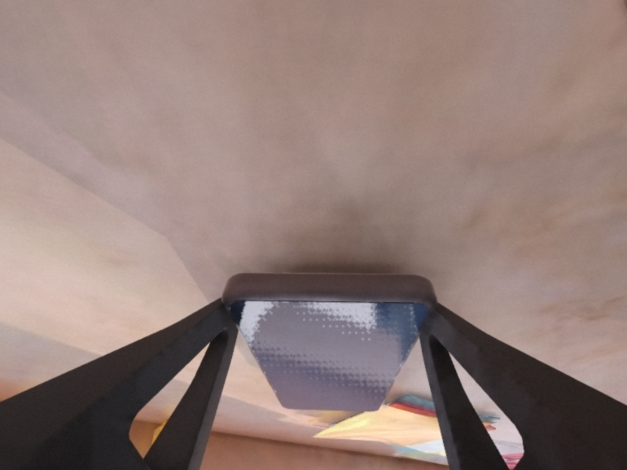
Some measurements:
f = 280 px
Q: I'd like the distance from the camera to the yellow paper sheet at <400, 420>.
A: The yellow paper sheet at <400, 420> sits 0.257 m from the camera.
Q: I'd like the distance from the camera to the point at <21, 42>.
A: The point at <21, 42> sits 0.067 m from the camera.
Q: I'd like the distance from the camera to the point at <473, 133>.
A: The point at <473, 133> sits 0.073 m from the camera.
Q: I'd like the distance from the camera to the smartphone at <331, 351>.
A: The smartphone at <331, 351> sits 0.124 m from the camera.
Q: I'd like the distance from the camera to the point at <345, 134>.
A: The point at <345, 134> sits 0.076 m from the camera.
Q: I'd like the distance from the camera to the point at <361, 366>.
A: The point at <361, 366> sits 0.136 m from the camera.
